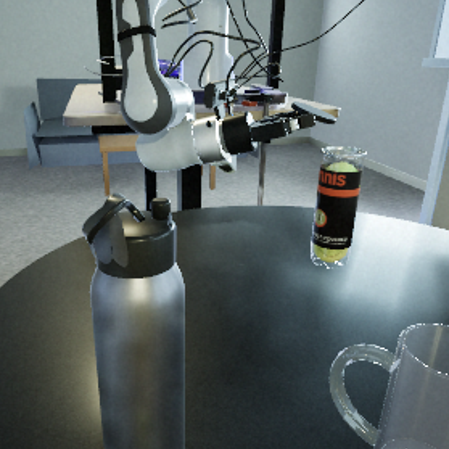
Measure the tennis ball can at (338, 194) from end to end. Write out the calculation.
Real size ~ 22.5 cm
Endpoints: (331, 268), (344, 146)
Apparent size = sqrt((344 - 331)**2 + (268 - 146)**2) = 123 px
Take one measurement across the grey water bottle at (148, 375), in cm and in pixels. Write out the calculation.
Real size ~ 7.6 cm
Endpoints: (96, 375), (184, 375)
Apparent size = 184 - 96 = 88 px
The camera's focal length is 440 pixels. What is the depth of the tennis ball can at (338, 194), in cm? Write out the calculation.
Depth = focal length * real size / apparent size = 440 * 22.5 / 123 = 80.5 cm
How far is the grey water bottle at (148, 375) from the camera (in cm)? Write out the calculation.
Depth = focal length * real size / apparent size = 440 * 7.6 / 88 = 38.0 cm
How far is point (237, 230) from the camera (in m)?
1.016
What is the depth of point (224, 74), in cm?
121.6
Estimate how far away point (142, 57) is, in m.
0.757
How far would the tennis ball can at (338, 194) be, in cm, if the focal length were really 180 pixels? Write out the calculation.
Depth = focal length * real size / apparent size = 180 * 22.5 / 123 = 32.9 cm
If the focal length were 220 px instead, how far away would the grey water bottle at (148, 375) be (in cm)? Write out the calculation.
Depth = focal length * real size / apparent size = 220 * 7.6 / 88 = 19.0 cm
